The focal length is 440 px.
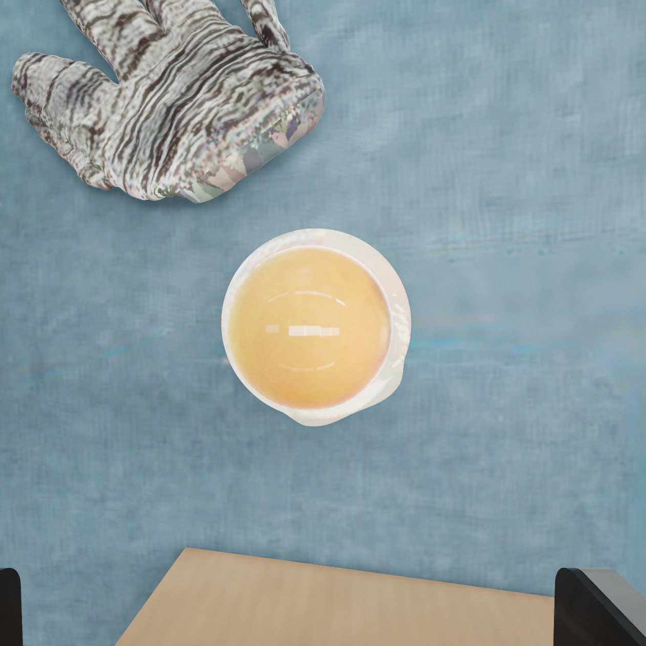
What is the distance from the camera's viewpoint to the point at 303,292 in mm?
153

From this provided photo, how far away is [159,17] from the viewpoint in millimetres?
198

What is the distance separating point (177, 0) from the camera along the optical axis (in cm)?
19.7

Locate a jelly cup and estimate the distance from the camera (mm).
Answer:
(329, 345), 152 mm

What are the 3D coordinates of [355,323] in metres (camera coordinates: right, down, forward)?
(0.012, 0.000, 0.155)

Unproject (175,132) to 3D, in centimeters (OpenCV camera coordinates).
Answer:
(-6.0, -7.8, 17.8)

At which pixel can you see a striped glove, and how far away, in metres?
[173,115], 0.181 metres

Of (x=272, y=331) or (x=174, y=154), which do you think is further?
(x=174, y=154)

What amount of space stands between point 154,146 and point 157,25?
0.062m

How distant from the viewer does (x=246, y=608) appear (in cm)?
18.4

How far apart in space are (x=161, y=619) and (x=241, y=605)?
0.032 metres

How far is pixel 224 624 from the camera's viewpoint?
0.175 m

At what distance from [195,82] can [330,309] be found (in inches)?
4.50

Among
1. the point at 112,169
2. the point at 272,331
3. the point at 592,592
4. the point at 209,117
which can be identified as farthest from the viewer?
the point at 112,169

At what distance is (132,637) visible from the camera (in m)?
0.166

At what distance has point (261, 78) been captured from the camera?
6.85 inches

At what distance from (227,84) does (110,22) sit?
0.070m

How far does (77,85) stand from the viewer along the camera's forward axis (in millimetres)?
201

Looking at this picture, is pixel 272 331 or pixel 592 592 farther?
pixel 272 331
